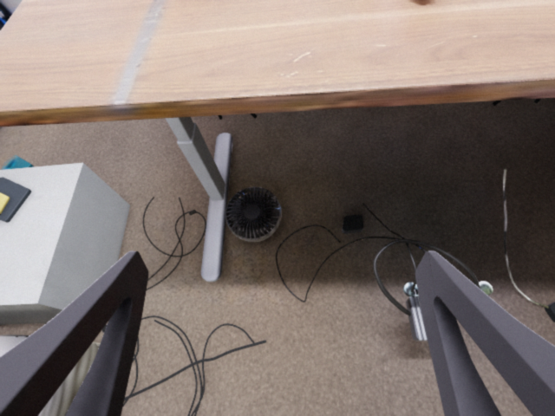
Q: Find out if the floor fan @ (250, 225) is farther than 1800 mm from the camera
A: no
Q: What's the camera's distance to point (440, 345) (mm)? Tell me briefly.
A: Around 100 mm.
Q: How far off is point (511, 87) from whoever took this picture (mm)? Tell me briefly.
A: Point (511, 87) sits about 295 mm away.
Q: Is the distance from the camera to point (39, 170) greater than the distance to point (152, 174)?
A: no
